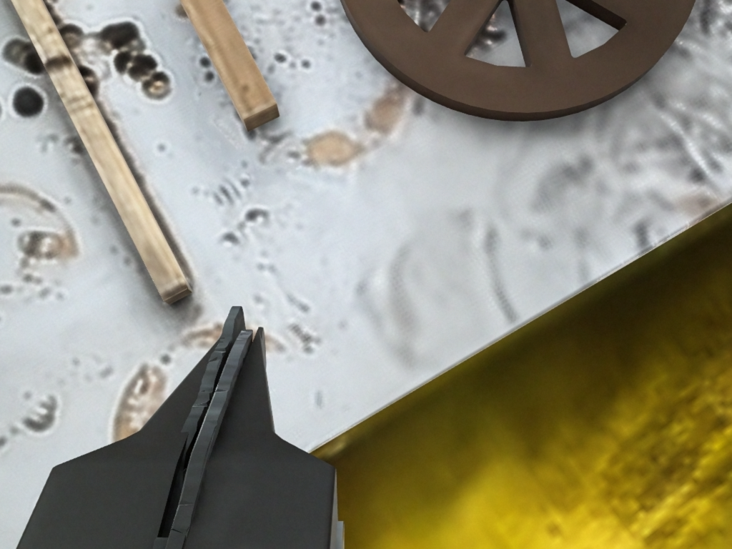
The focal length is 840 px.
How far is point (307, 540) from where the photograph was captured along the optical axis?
0.065 meters

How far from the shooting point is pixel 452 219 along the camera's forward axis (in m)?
0.280

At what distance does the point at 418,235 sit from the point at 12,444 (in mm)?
146

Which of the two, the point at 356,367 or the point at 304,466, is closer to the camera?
the point at 304,466

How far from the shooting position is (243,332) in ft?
0.327

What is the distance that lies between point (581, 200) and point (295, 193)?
96mm

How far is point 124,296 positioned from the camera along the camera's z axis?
0.275 metres

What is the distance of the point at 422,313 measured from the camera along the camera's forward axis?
274mm

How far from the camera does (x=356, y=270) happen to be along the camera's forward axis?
0.909 ft

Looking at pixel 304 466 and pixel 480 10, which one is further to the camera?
pixel 480 10

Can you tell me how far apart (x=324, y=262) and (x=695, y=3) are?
16.0cm

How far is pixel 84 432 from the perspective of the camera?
0.267m

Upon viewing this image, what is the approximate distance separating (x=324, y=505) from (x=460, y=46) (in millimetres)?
238

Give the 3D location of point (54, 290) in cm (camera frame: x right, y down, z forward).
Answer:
(-10.2, 0.5, 27.5)

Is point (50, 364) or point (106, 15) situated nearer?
point (50, 364)

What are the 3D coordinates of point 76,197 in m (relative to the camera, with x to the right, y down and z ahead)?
(-0.097, -0.026, 0.282)

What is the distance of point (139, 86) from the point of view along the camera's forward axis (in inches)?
11.38
